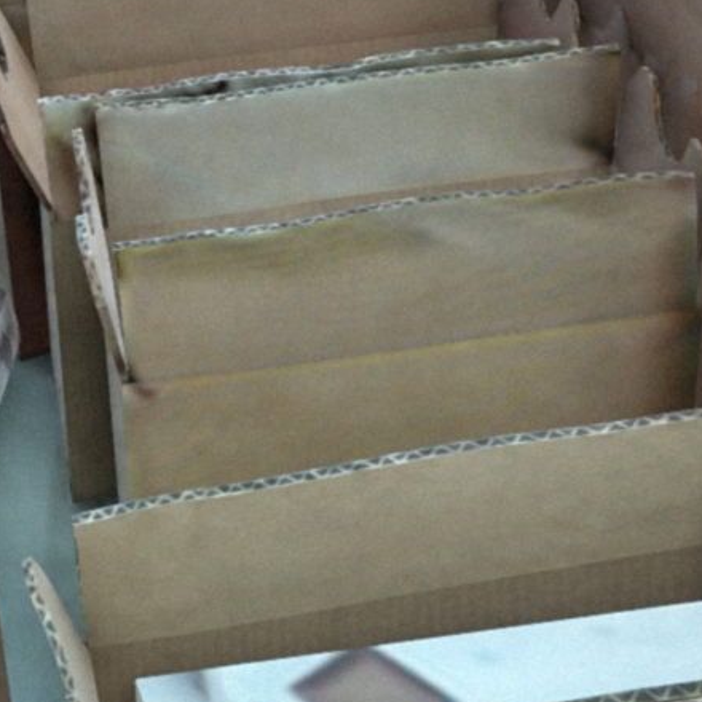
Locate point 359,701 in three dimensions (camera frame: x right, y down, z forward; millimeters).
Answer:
(3, 102, 723)

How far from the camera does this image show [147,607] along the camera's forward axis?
75.0 centimetres

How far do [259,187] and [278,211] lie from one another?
15 millimetres

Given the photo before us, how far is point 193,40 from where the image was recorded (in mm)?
1041

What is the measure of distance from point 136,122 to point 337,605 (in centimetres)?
23.9

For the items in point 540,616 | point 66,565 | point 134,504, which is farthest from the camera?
point 66,565

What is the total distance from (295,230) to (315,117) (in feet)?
0.306

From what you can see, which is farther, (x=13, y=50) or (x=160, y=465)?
(x=13, y=50)

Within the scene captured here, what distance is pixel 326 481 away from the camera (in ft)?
2.414

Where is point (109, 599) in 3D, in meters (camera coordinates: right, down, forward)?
(-0.073, 0.074, 0.746)

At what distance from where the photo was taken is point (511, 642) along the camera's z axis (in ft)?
2.437

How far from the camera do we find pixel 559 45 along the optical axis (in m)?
0.942

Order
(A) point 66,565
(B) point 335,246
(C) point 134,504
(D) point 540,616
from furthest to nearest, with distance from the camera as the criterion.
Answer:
(A) point 66,565
(B) point 335,246
(D) point 540,616
(C) point 134,504

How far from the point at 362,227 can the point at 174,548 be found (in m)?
0.163

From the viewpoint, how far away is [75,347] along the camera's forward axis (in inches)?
38.93

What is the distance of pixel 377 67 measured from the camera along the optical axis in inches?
36.81

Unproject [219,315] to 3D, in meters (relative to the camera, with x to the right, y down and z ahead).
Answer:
(-0.046, -0.012, 0.858)

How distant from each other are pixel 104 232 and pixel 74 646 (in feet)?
0.841

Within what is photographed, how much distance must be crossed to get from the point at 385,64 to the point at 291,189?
0.061 metres

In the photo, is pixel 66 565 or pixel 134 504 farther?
pixel 66 565

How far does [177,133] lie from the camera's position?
3.037ft

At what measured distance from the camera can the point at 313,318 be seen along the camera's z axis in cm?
86.5
